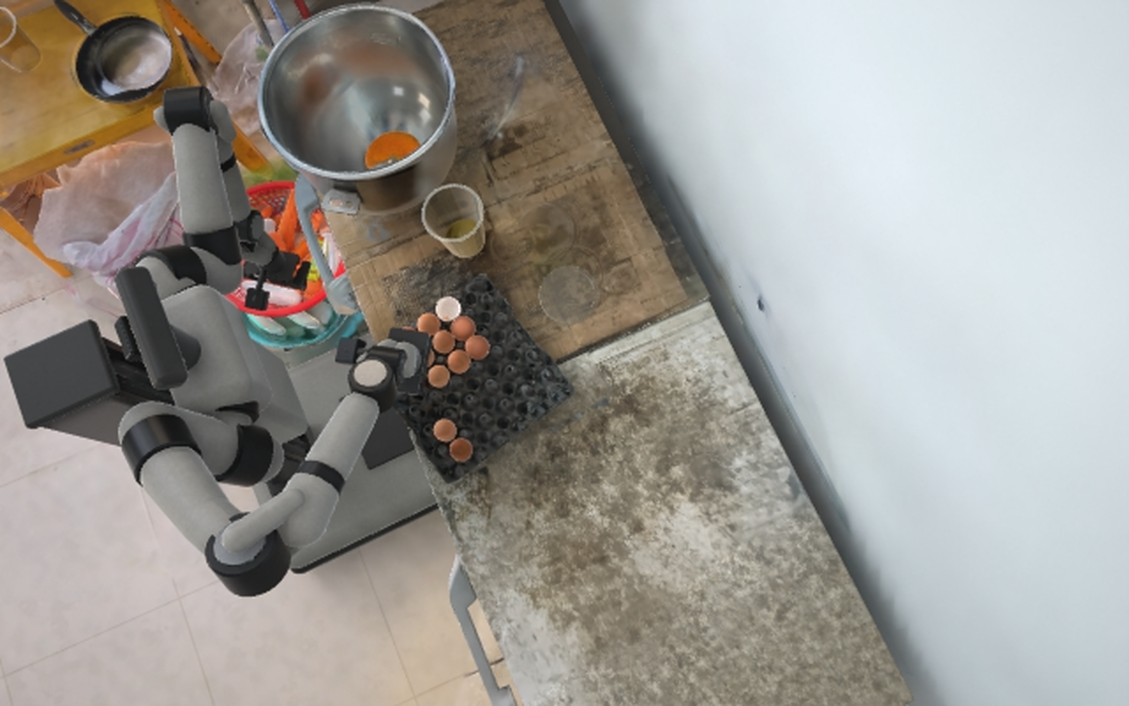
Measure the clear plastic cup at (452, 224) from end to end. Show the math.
True size ≈ 13.8 cm
Edges: (450, 183), (455, 255)
Size in the image = √((455 − 450)² + (255 − 183)²) = 72 px
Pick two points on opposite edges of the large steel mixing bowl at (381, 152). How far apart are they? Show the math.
True size ≈ 32.2 cm
Edges: (259, 109), (454, 109)
Size in the image = 454 − 259 = 195 px
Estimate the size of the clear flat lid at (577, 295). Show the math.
True size ≈ 11.2 cm
Edges: (539, 295), (599, 295)
Size in the image = 599 − 539 = 60 px
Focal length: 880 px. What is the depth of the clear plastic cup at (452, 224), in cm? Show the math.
Depth = focal length × true size / size in the image = 880 × 13.8 / 72 = 168.7 cm
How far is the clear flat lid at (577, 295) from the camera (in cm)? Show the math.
Depth = focal length × true size / size in the image = 880 × 11.2 / 60 = 164.3 cm
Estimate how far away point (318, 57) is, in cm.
156.3
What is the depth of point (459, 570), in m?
1.558
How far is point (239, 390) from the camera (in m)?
1.290
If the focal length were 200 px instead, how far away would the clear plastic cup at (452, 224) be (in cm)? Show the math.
Depth = focal length × true size / size in the image = 200 × 13.8 / 72 = 38.3 cm
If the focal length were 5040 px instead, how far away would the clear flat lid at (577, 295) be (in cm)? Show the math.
Depth = focal length × true size / size in the image = 5040 × 11.2 / 60 = 940.8 cm
